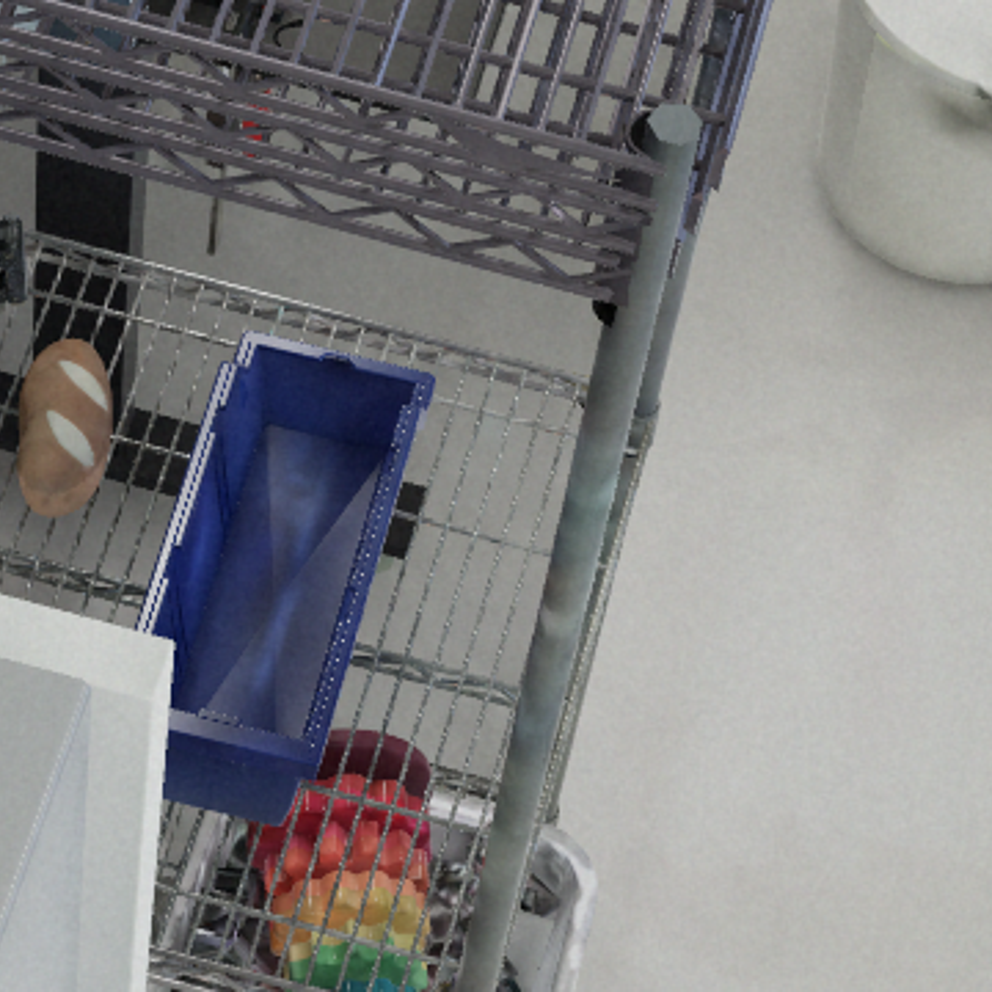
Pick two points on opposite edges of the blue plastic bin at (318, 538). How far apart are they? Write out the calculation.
True size: about 13.8 cm
Edge pixels: (163, 545), (365, 607)
Apparent size = sqrt((365 - 163)^2 + (607 - 545)^2) = 211 px
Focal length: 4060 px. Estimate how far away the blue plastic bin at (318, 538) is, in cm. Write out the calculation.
Distance from the camera = focal length * true size / apparent size = 4060 * 13.8 / 211 = 265.5 cm
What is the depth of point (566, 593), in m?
2.189
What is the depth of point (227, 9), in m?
1.909
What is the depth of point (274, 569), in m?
2.795
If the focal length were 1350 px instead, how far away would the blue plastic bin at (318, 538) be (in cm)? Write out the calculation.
Distance from the camera = focal length * true size / apparent size = 1350 * 13.8 / 211 = 88.3 cm
